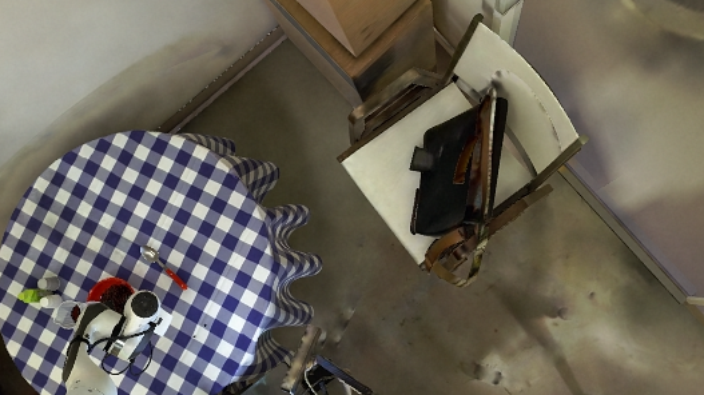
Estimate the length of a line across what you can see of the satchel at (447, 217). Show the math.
Real size ≈ 52.6 cm
Edge pixels: (439, 276), (462, 112)
Size in pixels = √((462 − 439)² + (276 − 112)²) = 166 px
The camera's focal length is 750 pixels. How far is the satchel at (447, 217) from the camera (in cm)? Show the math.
Distance = focal length × real size / size in pixels = 750 × 52.6 / 166 = 237.7 cm
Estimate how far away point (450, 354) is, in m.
2.837
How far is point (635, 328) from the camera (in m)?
2.733
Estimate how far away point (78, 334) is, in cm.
181.6
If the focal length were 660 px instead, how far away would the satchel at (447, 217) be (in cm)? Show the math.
Distance = focal length × real size / size in pixels = 660 × 52.6 / 166 = 209.1 cm
